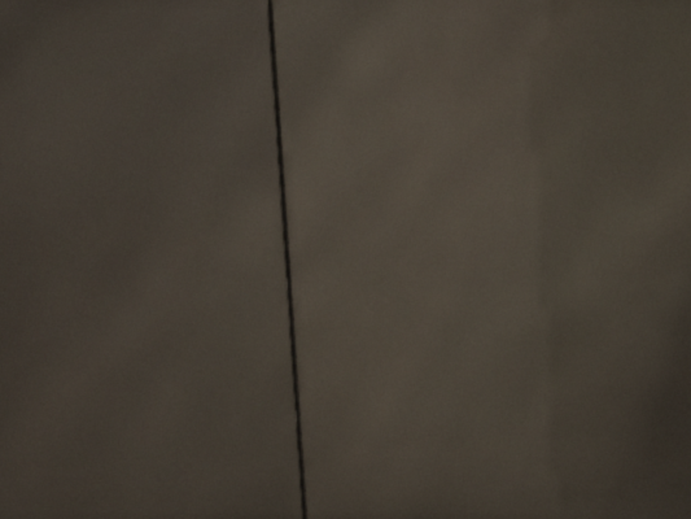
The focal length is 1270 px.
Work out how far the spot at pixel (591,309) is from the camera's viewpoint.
27.1 in.
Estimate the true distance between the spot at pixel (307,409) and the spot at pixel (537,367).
5.0 in.
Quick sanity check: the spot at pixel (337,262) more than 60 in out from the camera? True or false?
False.
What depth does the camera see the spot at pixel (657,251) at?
27.0 in.
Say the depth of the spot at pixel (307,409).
27.3 in.
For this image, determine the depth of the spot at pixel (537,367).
27.3 in.
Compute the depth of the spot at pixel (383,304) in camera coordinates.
27.0 in.
